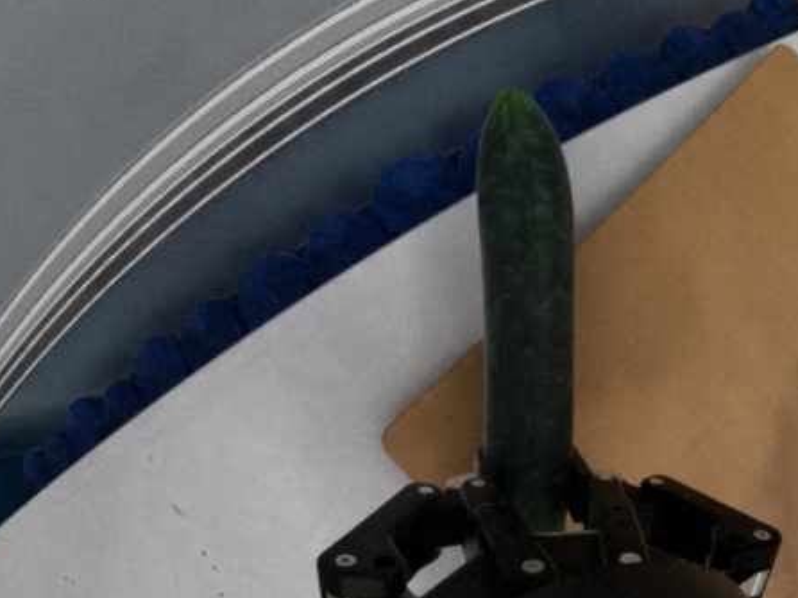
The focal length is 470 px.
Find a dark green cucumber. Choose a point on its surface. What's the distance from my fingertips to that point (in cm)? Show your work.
Where the fingertips would meet: at (523, 465), depth ≈ 20.4 cm
Dark green cucumber: at (516, 418), depth ≈ 17.5 cm
Ahead = object depth - fingertip depth = 17.5 - 20.4 = -2.9 cm
Right of the fingertips ≈ -0.9 cm
Down from the fingertips ≈ -2.8 cm
Total distance = sqrt(ahead^2 + right^2 + down^2) = sqrt((-2.9)^2 + (-0.9)^2 + (-2.8)^2) = 4.1 cm
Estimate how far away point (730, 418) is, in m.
0.213
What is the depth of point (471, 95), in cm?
56.1
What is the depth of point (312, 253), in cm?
40.2
